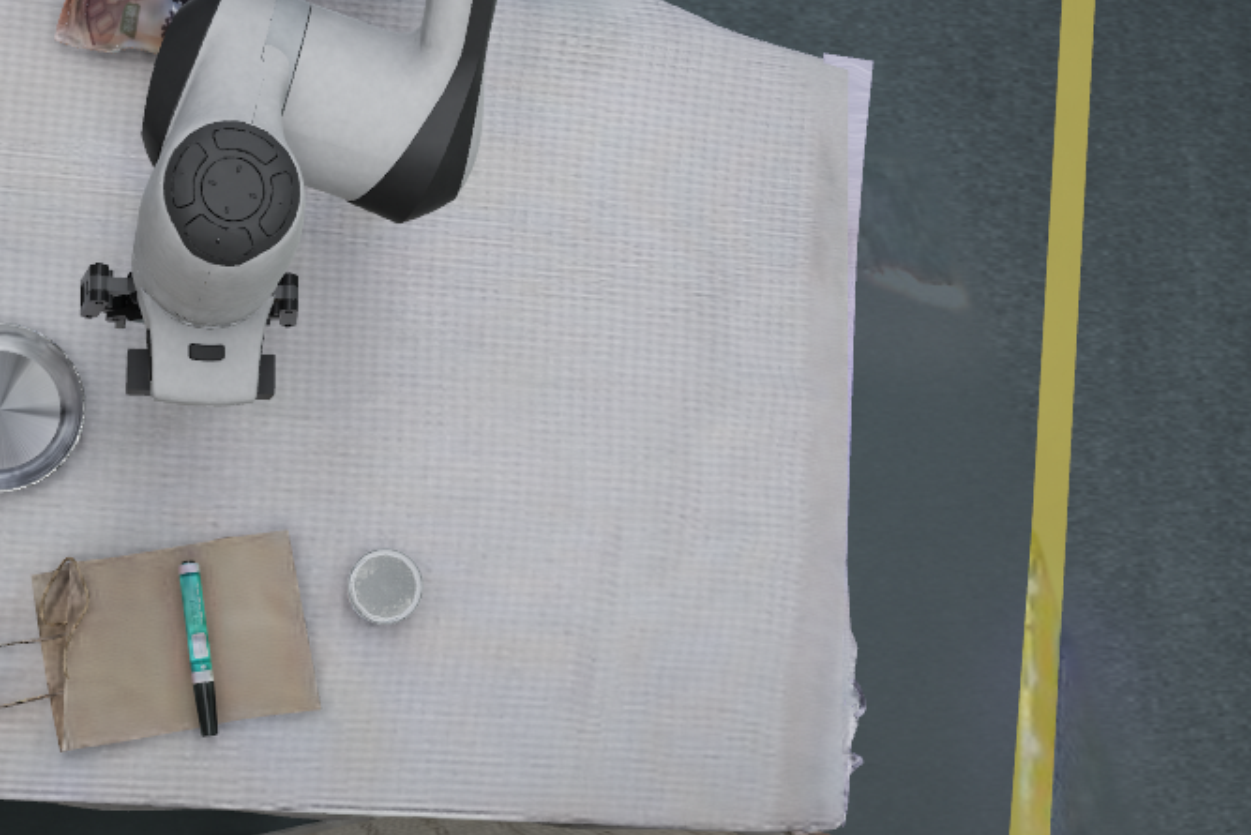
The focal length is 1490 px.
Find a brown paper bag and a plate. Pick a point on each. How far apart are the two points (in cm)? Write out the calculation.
Brown paper bag: pixel (113, 616), depth: about 117.9 cm
Plate: pixel (8, 423), depth: about 119.6 cm
Gap across the image: about 17.7 cm
Depth gap = 119.6 - 117.9 = 1.7 cm
Distance = sqrt(gap across the image^2 + depth gap^2) = sqrt(17.7^2 + 1.7^2) = 17.8 cm
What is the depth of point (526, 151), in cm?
128.8
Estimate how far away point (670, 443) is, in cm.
127.3
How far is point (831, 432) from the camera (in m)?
1.295
